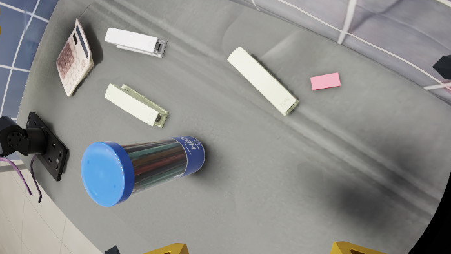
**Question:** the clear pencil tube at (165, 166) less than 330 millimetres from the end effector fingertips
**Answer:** yes

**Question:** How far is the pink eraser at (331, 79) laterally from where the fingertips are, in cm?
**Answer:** right 11 centimetres

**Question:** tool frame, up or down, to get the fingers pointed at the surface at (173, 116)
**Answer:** down

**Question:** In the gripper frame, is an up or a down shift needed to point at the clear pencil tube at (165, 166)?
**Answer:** down

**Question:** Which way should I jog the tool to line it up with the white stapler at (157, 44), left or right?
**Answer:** left

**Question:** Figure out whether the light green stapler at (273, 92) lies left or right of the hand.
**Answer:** right

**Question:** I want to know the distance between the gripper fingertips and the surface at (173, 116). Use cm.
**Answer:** 37 centimetres

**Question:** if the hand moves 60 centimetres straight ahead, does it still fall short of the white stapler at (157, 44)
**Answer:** no

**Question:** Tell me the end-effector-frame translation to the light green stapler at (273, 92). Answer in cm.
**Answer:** right 2 centimetres; down 3 centimetres; forward 28 centimetres

